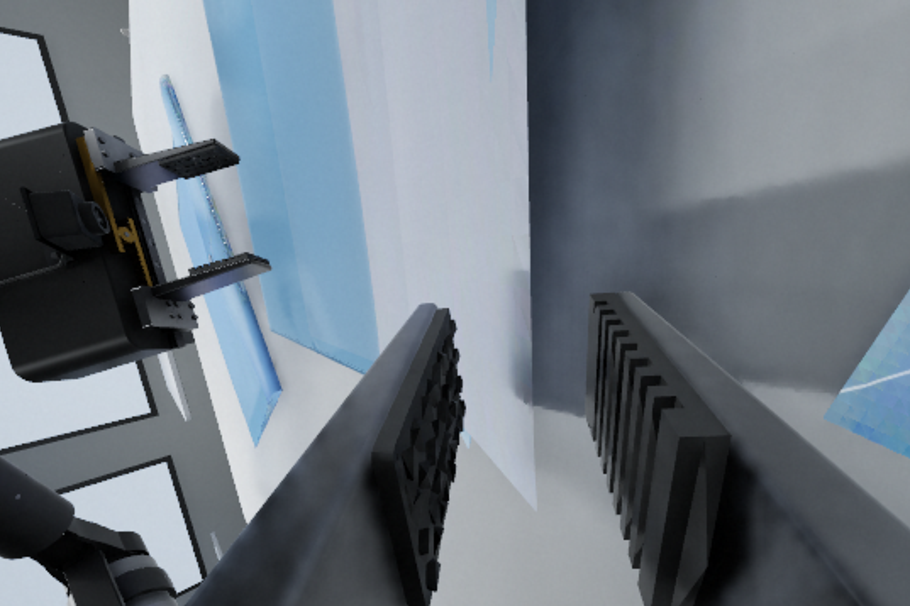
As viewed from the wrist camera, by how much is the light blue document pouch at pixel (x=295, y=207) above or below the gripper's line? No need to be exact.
0.01 metres up.
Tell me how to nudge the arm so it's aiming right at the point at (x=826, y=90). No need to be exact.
0.04 metres to the right, 0.04 metres up.
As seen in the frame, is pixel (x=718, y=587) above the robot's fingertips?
No.
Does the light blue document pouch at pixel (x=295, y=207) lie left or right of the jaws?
Left.
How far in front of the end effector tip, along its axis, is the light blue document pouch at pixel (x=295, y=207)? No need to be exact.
0.16 metres.
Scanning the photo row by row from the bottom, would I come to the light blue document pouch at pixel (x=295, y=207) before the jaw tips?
No.
